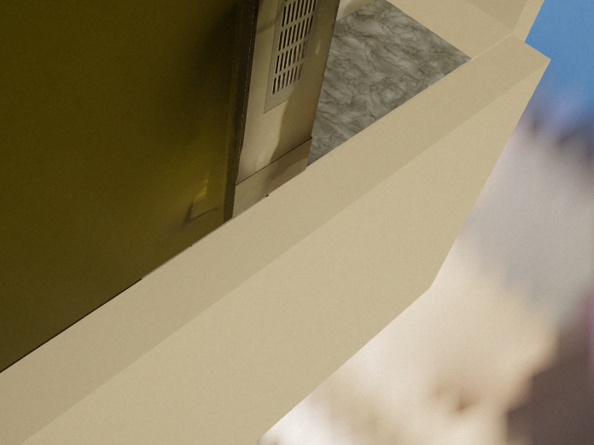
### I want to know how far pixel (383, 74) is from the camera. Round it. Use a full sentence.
The estimated depth of pixel (383, 74) from the camera is 133 centimetres.

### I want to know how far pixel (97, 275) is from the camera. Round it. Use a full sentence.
The estimated depth of pixel (97, 275) from the camera is 91 centimetres.

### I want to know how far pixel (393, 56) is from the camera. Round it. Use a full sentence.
The estimated depth of pixel (393, 56) from the camera is 137 centimetres.

